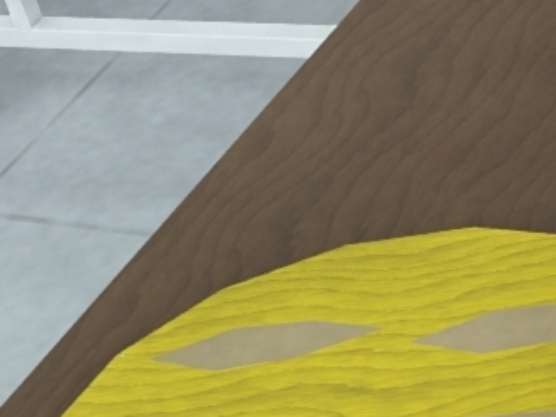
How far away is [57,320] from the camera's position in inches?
88.60

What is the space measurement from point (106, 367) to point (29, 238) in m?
1.804

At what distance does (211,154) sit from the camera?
7.871 ft

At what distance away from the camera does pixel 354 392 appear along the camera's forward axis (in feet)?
1.777

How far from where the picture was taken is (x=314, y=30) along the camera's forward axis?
90.79 inches

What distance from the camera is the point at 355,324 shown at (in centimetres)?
56.1

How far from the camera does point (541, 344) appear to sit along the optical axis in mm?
538

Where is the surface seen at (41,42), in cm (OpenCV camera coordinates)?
(-21.4, -15.0, 245.4)

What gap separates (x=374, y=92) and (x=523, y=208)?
70 mm

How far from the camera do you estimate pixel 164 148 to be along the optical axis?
7.974 ft

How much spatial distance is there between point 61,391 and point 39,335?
1.669 m

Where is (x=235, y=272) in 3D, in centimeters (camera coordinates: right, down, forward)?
(-0.9, 1.4, 59.8)

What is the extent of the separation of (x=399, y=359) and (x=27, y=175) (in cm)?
192.9

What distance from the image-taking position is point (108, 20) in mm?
2422

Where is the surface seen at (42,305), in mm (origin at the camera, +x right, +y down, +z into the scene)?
(-198, 82, 2275)

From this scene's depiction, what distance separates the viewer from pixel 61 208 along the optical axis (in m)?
2.395

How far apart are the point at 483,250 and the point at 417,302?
0.066ft
